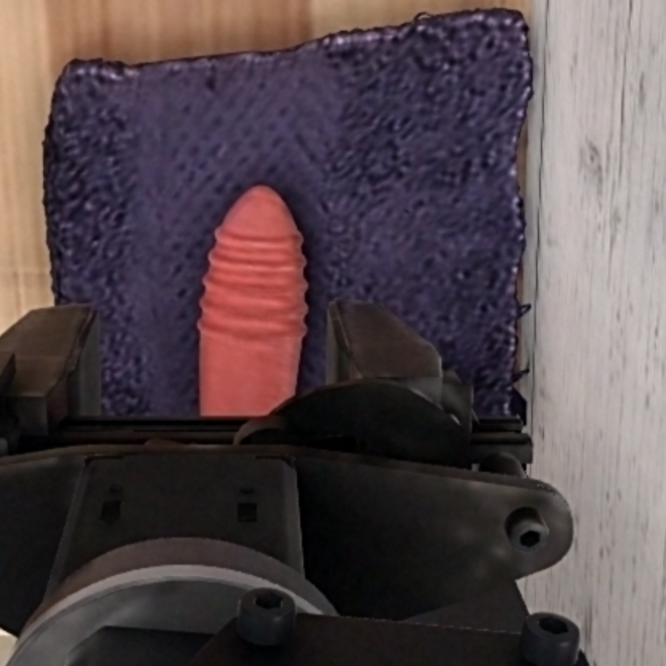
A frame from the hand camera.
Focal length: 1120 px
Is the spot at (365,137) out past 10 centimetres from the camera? Yes.
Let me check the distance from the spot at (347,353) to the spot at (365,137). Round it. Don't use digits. Nine centimetres.
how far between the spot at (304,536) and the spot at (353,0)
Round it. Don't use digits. Fourteen centimetres.
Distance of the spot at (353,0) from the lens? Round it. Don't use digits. Twenty-five centimetres.
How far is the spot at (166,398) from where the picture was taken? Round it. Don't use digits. Twenty-seven centimetres.
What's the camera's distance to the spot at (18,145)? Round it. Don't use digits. Twenty-six centimetres.
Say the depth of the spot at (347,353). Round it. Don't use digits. Seventeen centimetres.
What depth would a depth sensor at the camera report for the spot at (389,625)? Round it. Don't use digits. Ten centimetres.
